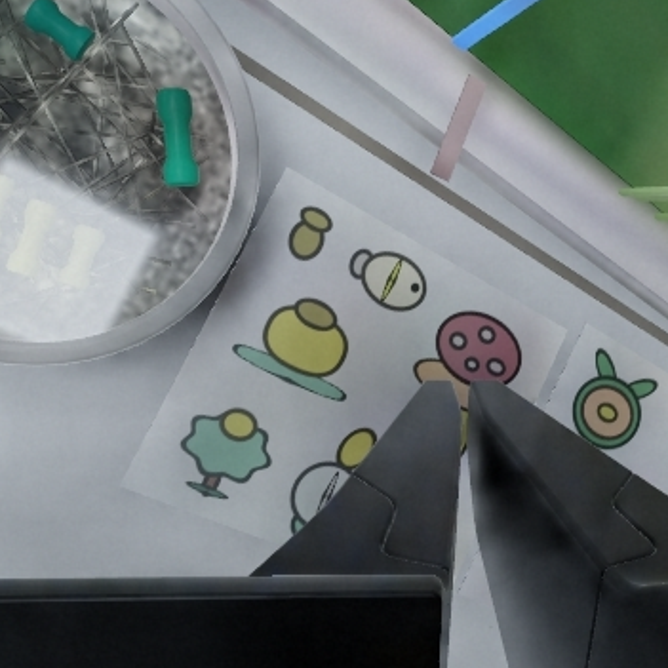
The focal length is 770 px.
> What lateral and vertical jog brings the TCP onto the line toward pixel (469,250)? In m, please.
Right: 0.008 metres and up: 0.004 metres.
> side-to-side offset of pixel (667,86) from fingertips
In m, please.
Right: 0.052 metres.
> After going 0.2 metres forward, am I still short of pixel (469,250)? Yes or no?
No.
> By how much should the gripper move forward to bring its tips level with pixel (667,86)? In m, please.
~0.080 metres.
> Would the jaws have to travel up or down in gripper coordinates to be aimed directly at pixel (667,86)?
Up.
